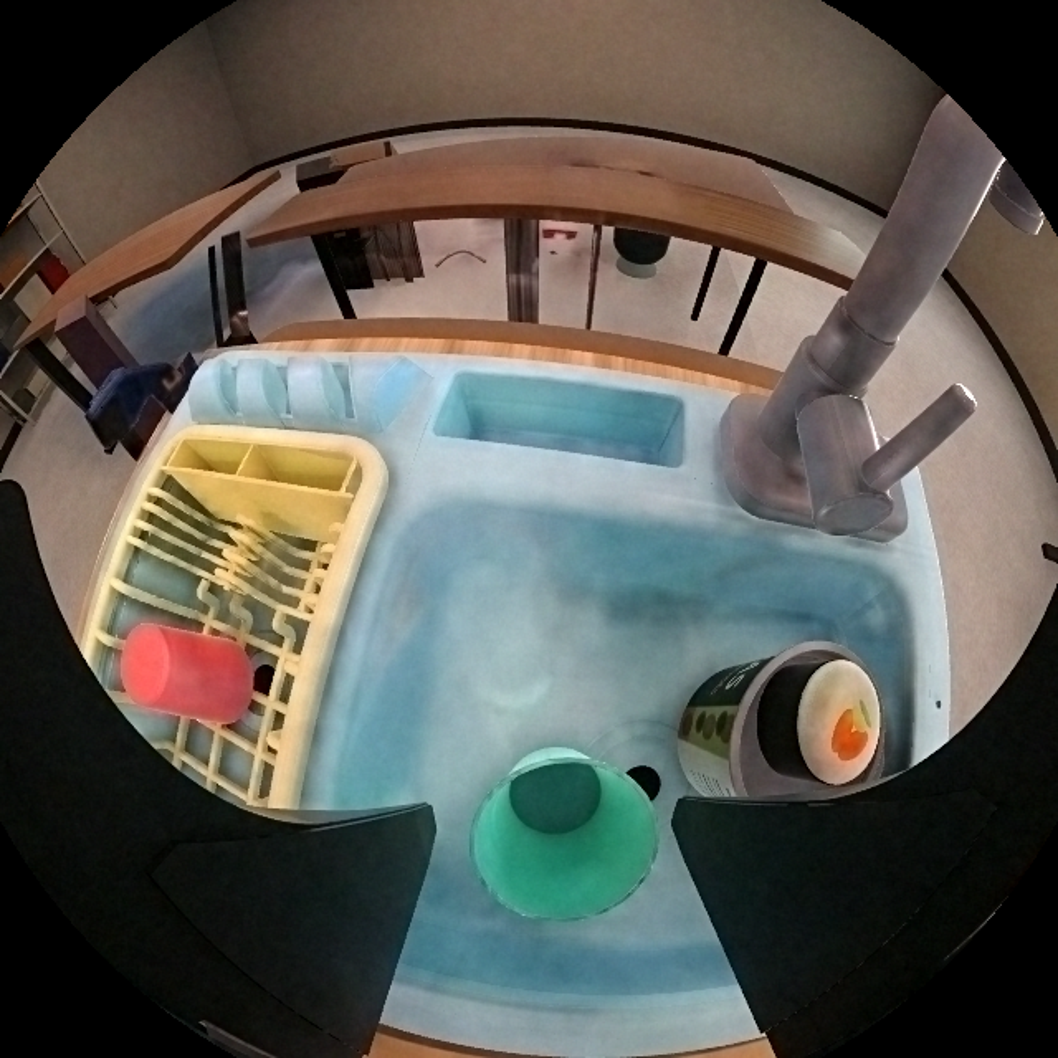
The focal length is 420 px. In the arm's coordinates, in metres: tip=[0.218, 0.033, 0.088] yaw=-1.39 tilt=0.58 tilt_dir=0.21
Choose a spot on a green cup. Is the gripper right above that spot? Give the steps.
Green cup: at (543, 840)
Spot straight below the gripper: (550, 782)
Gap right in the image ≈ -0.003 m
Gap up in the image ≈ -0.024 m
Image right, in the arm's axes = (cos(yaw), sin(yaw)) = (cos(-1.39), sin(-1.39)) = (0.180, -0.984)
Image up, in the arm's axes = (-sin(yaw), cos(yaw)) = (0.984, 0.180)
Move = gap right · image right + gap up · image up = -0.003 · (0.180, -0.984) + (-0.024) · (0.984, 0.180) = (-0.024, -0.001) m
New position = tip + move = (0.218, 0.033) + (-0.024, -0.001) = (0.194, 0.032) m
Length of the move = √((-0.024)² + (-0.001)²) = 0.024 m
Lined up (within 0.02 m)? 0.024 ≥ 0.02, so no
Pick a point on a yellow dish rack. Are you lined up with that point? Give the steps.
Yellow dish rack: at (265, 470)
Spot straight below the gripper: (550, 782)
Gap right in the image ≈ -0.122 m
Gap up in the image ≈ 0.119 m
Image right, in the arm's axes = (cos(yaw), sin(yaw)) = (cos(-1.39), sin(-1.39)) = (0.180, -0.984)
Image up, in the arm's axes = (-sin(yaw), cos(yaw)) = (0.984, 0.180)
Move = gap right · image right + gap up · image up = -0.122 · (0.180, -0.984) + 0.119 · (0.984, 0.180) = (0.095, 0.141) m
New position = tip + move = (0.218, 0.033) + (0.095, 0.141) = (0.313, 0.174) m
Length of the move = √(0.095² + 0.141²) = 0.170 m
Lined up (within 0.02 m)? 0.170 ≥ 0.02, so no
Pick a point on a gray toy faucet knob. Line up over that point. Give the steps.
Gray toy faucet knob: at (843, 486)
Spot straight below the gripper: (550, 782)
Gap right in the image ≈ 0.073 m
Gap up in the image ≈ 0.077 m
Image right, in the arm's axes = (cos(yaw), sin(yaw)) = (cos(-1.39), sin(-1.39)) = (0.180, -0.984)
Image up, in the arm's axes = (-sin(yaw), cos(yaw)) = (0.984, 0.180)
Move = gap right · image right + gap up · image up = 0.073 · (0.180, -0.984) + 0.077 · (0.984, 0.180) = (0.089, -0.058) m
New position = tip + move = (0.218, 0.033) + (0.089, -0.058) = (0.307, -0.025) m
Length of the move = √(0.089² + (-0.058)²) = 0.106 m
Lined up before moving (within 0.02 m)? 0.106 ≥ 0.02, so no
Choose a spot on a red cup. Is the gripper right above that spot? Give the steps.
Red cup: at (166, 678)
Spot straight below the gripper: (550, 782)
Gap right in the image ≈ -0.140 m
Gap up in the image ≈ 0.026 m
Image right, in the arm's axes = (cos(yaw), sin(yaw)) = (cos(-1.39), sin(-1.39)) = (0.180, -0.984)
Image up, in the arm's axes = (-sin(yaw), cos(yaw)) = (0.984, 0.180)
Move = gap right · image right + gap up · image up = -0.140 · (0.180, -0.984) + 0.026 · (0.984, 0.180) = (0.000, 0.142) m
New position = tip + move = (0.218, 0.033) + (0.000, 0.142) = (0.218, 0.175) m
Length of the move = √(0.000² + 0.142²) = 0.142 m
Lined up (within 0.02 m)? 0.142 ≥ 0.02, so no
